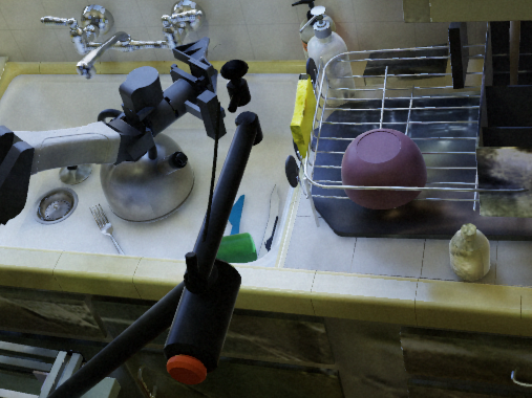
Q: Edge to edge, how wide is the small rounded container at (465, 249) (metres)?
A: About 0.06 meters.
